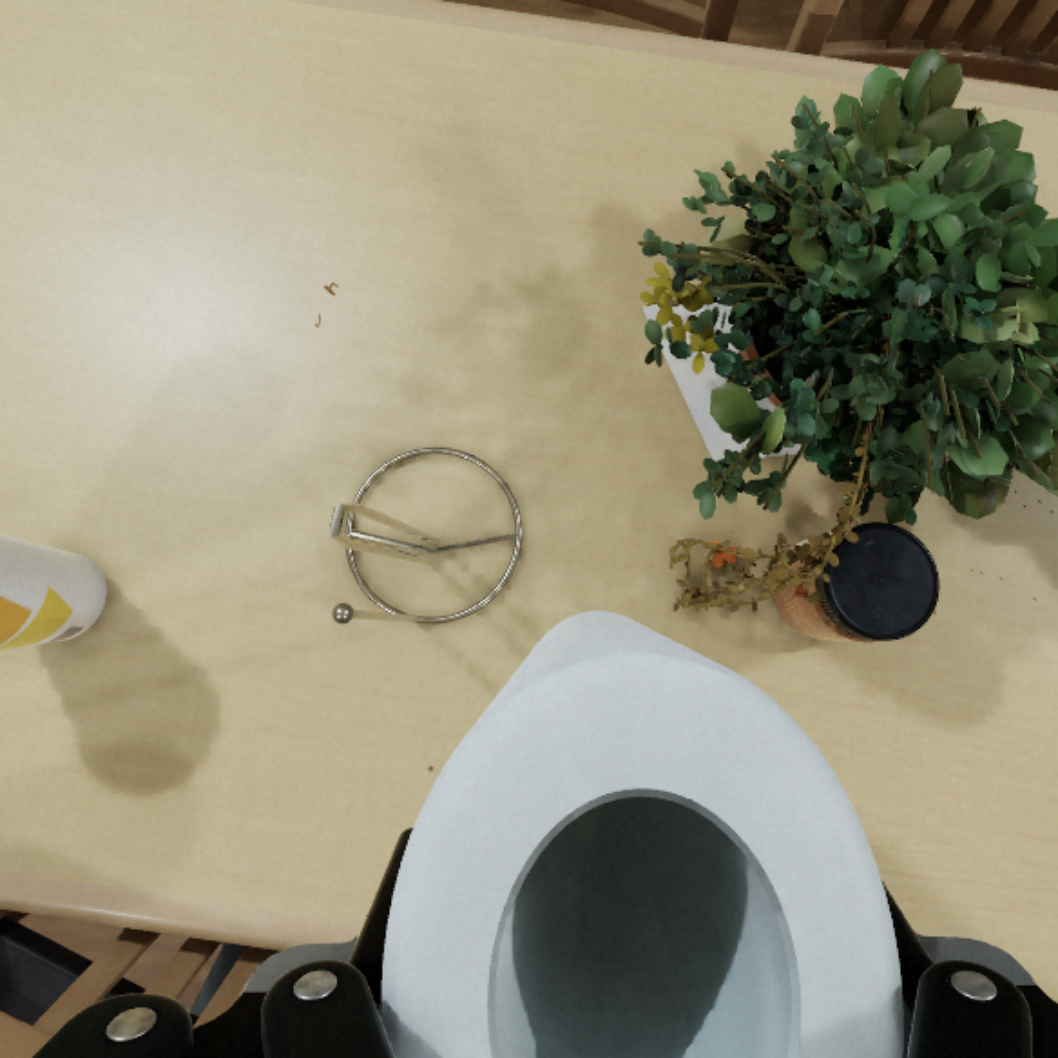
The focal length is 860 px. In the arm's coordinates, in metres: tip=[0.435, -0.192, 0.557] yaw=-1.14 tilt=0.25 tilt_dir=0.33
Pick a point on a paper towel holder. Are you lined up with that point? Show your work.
Paper towel holder: pixel (339, 511)
Where the gripper would land: (569, 673)
Offset right in the image ≈ -0.108 m
Offset up in the image ≈ 0.087 m
Image right, in the arm's axes = (cos(yaw), sin(yaw)) = (cos(-1.14), sin(-1.14)) = (0.418, -0.909)
Image up, in the arm's axes = (-sin(yaw), cos(yaw)) = (0.909, 0.418)
Move = offset right × image right + offset up × image up = -0.108 × (0.418, -0.909) + 0.087 × (0.909, 0.418) = (0.034, 0.135) m
New position = tip + move = (0.435, -0.192) + (0.034, 0.135) = (0.469, -0.057) m
Length of the move = √(0.034² + 0.135²) = 0.139 m
Lined up (within 0.02 m)? 0.139 ≥ 0.02, so no
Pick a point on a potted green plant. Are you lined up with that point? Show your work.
Potted green plant: pixel (913, 230)
Where the gripper would land: (569, 673)
Offset right in the image ≈ 0.196 m
Offset up in the image ≈ 0.263 m
Image right, in the arm's axes = (cos(yaw), sin(yaw)) = (cos(-1.14), sin(-1.14)) = (0.418, -0.909)
Image up, in the arm's axes = (-sin(yaw), cos(yaw)) = (0.909, 0.418)
Move = offset right × image right + offset up × image up = 0.196 × (0.418, -0.909) + 0.263 × (0.909, 0.418) = (0.321, -0.068) m
New position = tip + move = (0.435, -0.192) + (0.321, -0.068) = (0.756, -0.260) m
Length of the move = √(0.321² + (-0.068)²) = 0.328 m
Lined up (within 0.02 m)? 0.328 ≥ 0.02, so no
